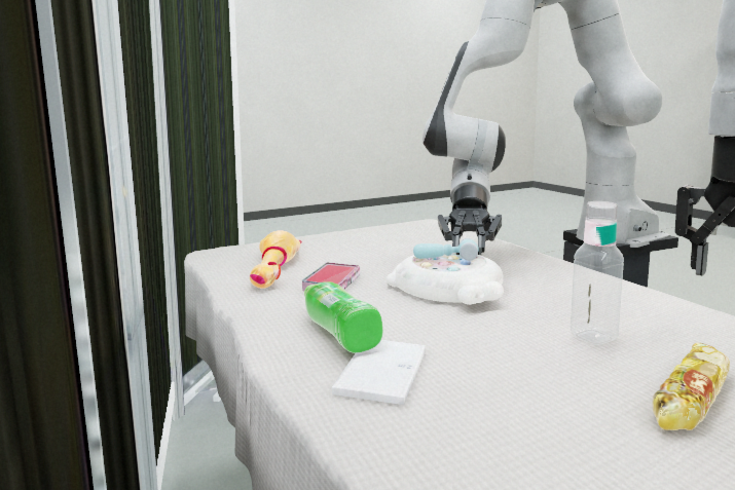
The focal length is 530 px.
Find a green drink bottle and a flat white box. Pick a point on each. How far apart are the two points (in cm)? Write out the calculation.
Green drink bottle: at (357, 329), depth: about 75.2 cm
Flat white box: at (397, 370), depth: about 70.5 cm
Offset in the image plane: about 6.9 cm
Depth offset = 75.2 - 70.5 = 4.7 cm
Distance = sqrt(offset in the image plane^2 + depth offset^2) = sqrt(6.9^2 + 4.7^2) = 8.3 cm
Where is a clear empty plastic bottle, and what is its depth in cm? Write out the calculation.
Position in the image: (586, 312)
Edge pixels: (593, 344), (601, 223)
Size in the image = sqrt((601 - 593)^2 + (344 - 223)^2) = 121 px
Physical size: about 18.1 cm
Distance from the camera = focal length * physical size / size in the image = 530 * 18.1 / 121 = 79.3 cm
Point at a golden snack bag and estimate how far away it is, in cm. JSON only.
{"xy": [678, 393], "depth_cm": 59.8}
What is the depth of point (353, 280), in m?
1.08
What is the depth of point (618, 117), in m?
1.19
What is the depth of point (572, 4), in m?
1.19
